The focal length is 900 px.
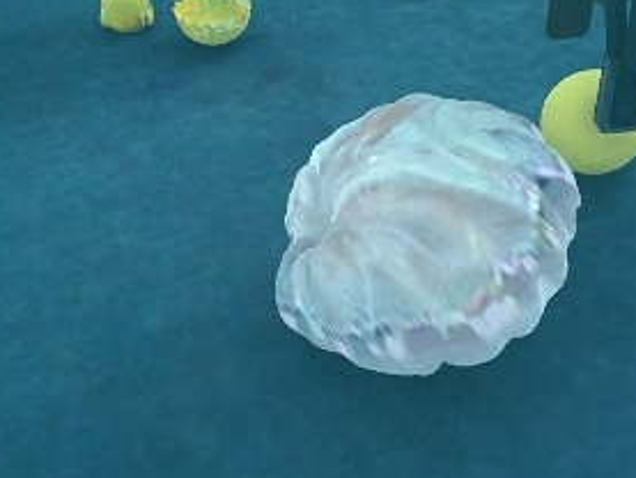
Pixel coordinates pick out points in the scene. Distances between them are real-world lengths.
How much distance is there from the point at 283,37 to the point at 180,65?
6.8cm

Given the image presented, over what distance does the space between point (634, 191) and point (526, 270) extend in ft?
0.52

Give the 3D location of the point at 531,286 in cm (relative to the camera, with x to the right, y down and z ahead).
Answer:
(7.2, 1.6, 30.4)

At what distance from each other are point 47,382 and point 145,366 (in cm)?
3.9

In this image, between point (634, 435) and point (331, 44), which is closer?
point (634, 435)

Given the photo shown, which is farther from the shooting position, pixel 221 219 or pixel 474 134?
pixel 221 219

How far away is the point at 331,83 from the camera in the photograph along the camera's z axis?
51.8 cm

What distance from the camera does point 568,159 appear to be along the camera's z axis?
426 millimetres

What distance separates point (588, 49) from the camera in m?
0.53

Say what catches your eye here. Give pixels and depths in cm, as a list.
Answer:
- white ruffled ball (412, 214): 29.3 cm
- small yellow lumpy toy (125, 1): 55.6 cm
- yellow scalloped cup (219, 17): 56.9 cm

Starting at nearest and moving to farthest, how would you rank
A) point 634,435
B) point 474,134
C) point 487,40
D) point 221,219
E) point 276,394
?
1. point 474,134
2. point 634,435
3. point 276,394
4. point 221,219
5. point 487,40

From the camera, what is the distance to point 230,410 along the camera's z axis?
34.9cm

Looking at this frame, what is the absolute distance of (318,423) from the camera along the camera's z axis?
342mm

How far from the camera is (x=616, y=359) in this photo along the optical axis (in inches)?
14.05

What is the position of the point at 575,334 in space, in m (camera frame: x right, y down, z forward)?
(0.105, 0.039, 0.368)

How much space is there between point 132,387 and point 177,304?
0.05m

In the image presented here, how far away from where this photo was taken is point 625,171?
1.460ft

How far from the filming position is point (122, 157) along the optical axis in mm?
474
